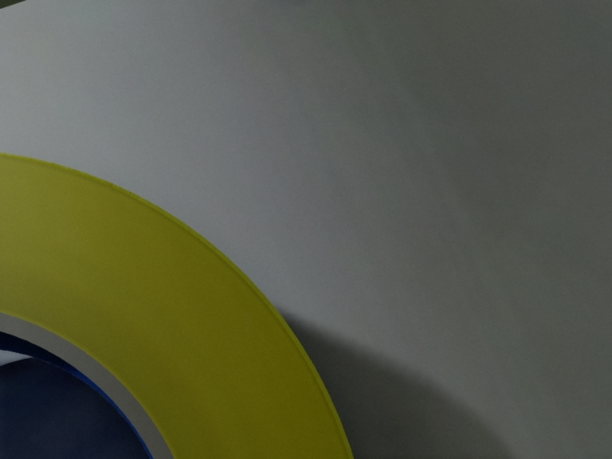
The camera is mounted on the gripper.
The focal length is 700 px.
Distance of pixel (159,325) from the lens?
10.1 cm
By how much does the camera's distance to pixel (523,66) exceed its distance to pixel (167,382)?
8.3 cm
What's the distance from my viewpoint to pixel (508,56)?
18.2 cm
